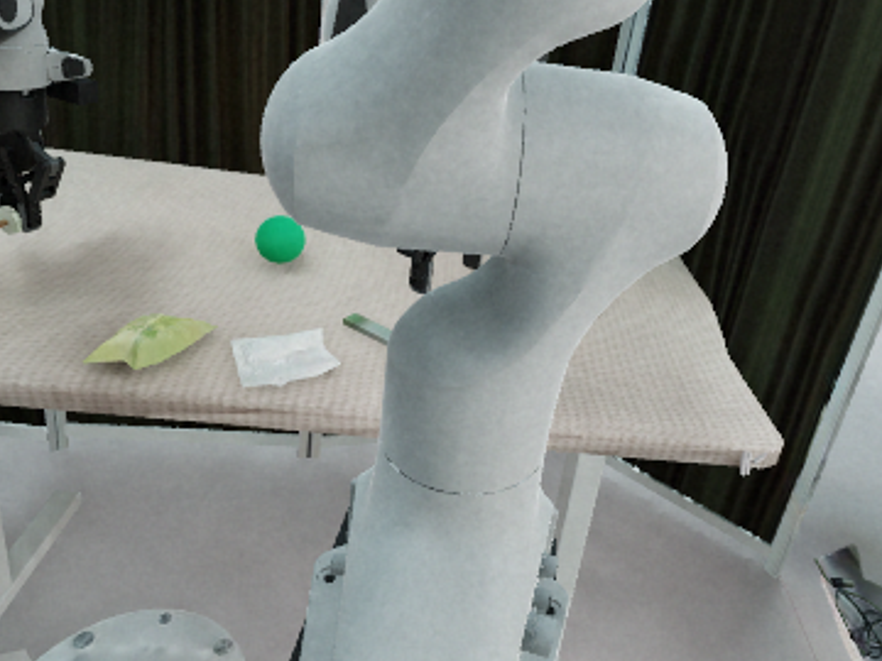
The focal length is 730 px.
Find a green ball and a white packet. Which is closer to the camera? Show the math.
Green ball: pixel (280, 248), depth ≈ 94.8 cm
White packet: pixel (260, 356), depth ≈ 76.4 cm
Comparison: 76.4 < 94.8
Answer: white packet
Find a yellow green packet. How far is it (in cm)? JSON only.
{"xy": [138, 351], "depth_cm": 72.1}
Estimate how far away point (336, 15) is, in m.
0.546
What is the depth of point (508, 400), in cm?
41.1
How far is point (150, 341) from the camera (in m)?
0.733
